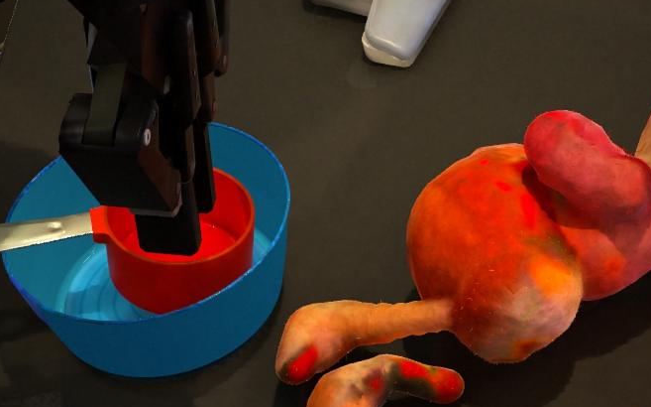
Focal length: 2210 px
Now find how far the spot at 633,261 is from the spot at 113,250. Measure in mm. 210 mm
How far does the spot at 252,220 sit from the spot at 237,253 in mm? 16 mm
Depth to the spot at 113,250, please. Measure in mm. 892 mm
